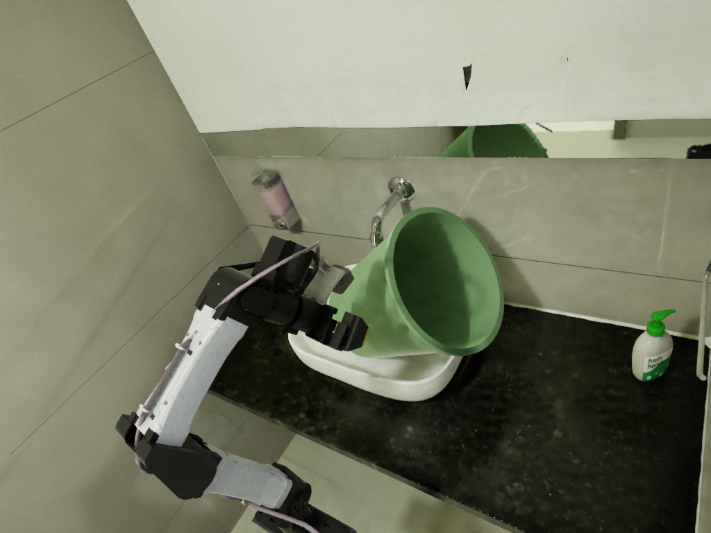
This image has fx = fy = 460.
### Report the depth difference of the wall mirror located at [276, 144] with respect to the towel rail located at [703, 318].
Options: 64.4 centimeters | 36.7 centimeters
64.4 centimeters

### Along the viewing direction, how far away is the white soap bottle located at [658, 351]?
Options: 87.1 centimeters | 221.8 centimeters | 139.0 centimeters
87.1 centimeters

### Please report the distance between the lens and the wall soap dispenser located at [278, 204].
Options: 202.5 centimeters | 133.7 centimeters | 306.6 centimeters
133.7 centimeters

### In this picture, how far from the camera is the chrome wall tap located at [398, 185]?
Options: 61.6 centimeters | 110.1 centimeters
110.1 centimeters

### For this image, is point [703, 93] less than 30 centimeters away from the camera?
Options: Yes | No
No

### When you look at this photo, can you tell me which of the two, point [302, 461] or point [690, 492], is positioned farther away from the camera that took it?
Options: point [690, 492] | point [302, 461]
point [302, 461]

